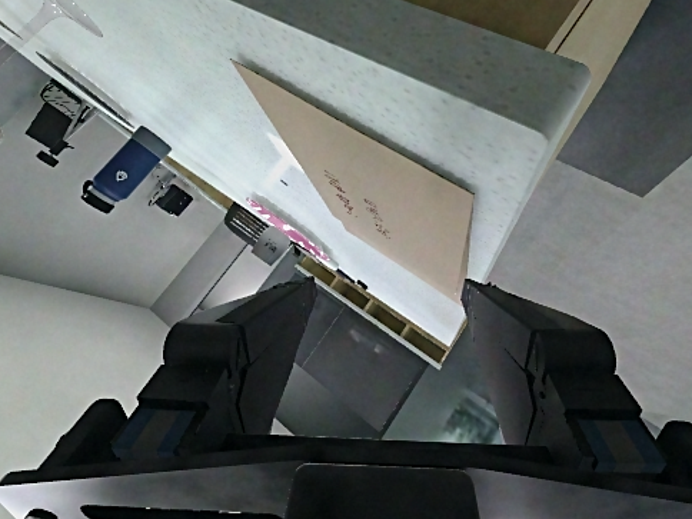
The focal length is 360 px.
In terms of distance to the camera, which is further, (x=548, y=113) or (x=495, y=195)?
(x=495, y=195)

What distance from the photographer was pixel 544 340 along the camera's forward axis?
87mm

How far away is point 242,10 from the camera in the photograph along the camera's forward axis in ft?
0.560

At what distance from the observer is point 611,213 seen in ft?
4.803

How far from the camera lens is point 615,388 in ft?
0.260

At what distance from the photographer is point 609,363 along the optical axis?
0.083 metres

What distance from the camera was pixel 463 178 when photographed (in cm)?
17.0

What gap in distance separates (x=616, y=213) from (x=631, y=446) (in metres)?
1.779

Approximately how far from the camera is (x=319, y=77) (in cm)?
17.8

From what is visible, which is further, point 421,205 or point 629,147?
point 629,147

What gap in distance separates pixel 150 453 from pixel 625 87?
1.365m

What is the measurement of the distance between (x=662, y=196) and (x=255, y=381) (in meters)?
1.645

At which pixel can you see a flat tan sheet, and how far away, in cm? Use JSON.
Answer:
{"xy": [421, 203], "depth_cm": 21.7}

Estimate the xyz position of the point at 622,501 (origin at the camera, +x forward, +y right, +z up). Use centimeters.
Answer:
(5.7, 4.6, -4.0)

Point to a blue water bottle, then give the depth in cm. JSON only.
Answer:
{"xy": [105, 185], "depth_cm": 97.0}

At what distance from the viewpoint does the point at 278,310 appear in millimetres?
125

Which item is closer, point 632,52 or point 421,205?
point 421,205

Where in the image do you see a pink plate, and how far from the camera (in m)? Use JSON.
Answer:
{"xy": [279, 225], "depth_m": 0.890}

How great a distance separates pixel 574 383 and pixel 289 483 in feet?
0.217

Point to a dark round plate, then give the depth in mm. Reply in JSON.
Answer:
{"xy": [93, 89], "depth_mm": 860}

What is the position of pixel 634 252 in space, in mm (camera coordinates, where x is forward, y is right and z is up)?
(1582, 1363, 36)
